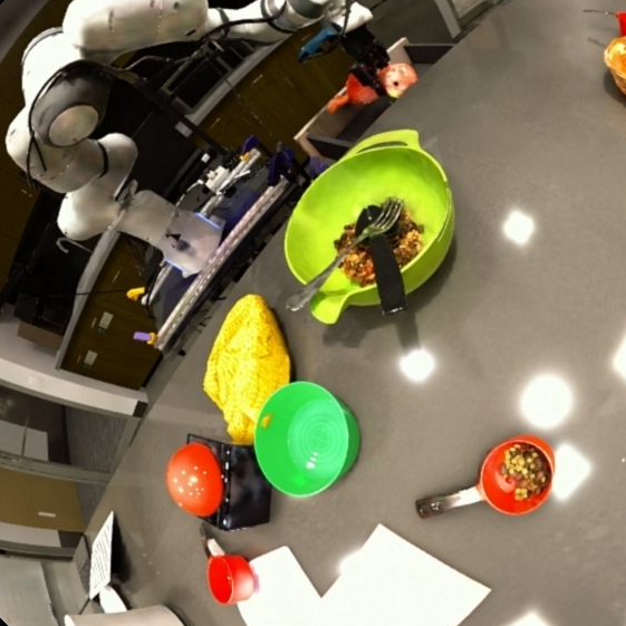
Prompt: How far is the green container at (304, 463) from where the picture was taken (centimeters)?
Response: 32.3 cm

Prompt: Depth reading at the black box at (236, 490) (centimeters)?
Response: 29.2 cm

Prompt: I need the actual distance from the yellow cloth at (241, 350) to the small red measuring cup at (493, 491), not the on-screen one. (Unit: centimeters)
Response: 30.5 cm

Prompt: Need to know the nearer one: the yellow cloth at (241, 350) or pixel (395, 604).
Response: Pixel (395, 604)

Prompt: Tell me how far it is between the black box at (236, 490) and the green bowl at (308, 250). (Unit: centimeters)
Response: 29.3 cm

